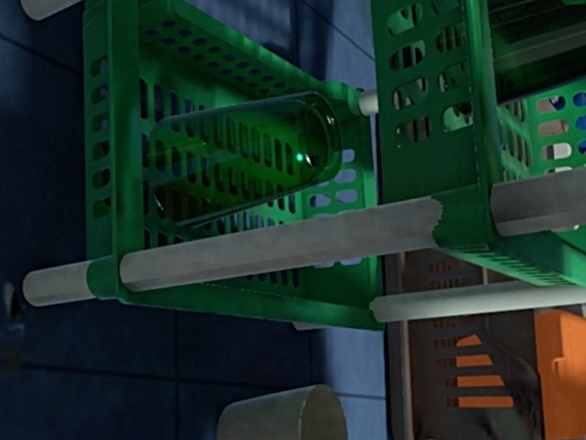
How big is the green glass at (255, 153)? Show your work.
Actual span: about 13.3 cm
Opposite edges: (147, 180), (340, 132)
Apparent span = sqrt((340 - 147)^2 + (180 - 132)^2) = 199 px
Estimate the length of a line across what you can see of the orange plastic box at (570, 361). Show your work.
Actual span: about 11.7 cm
Opposite edges: (565, 310), (578, 437)
Apparent span = sqrt((578 - 565)^2 + (437 - 310)^2) = 128 px
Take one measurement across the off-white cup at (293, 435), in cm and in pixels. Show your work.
Actual span: about 10.1 cm
Opposite edges: (216, 435), (347, 435)
Apparent span = 347 - 216 = 131 px
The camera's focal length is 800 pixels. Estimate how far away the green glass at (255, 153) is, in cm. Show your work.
Depth = focal length * actual span / apparent span = 800 * 13.3 / 199 = 53.5 cm
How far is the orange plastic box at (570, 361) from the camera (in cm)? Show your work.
Depth = focal length * actual span / apparent span = 800 * 11.7 / 128 = 73.1 cm
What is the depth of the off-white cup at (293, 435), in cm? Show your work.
Depth = focal length * actual span / apparent span = 800 * 10.1 / 131 = 61.7 cm
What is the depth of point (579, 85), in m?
0.60
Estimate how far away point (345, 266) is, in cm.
70.0
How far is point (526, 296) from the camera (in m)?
0.61
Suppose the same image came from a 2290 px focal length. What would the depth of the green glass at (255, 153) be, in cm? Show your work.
Depth = focal length * actual span / apparent span = 2290 * 13.3 / 199 = 153.1 cm
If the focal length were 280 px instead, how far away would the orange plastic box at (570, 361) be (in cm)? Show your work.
Depth = focal length * actual span / apparent span = 280 * 11.7 / 128 = 25.6 cm
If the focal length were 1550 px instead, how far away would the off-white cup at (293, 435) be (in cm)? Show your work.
Depth = focal length * actual span / apparent span = 1550 * 10.1 / 131 = 119.5 cm
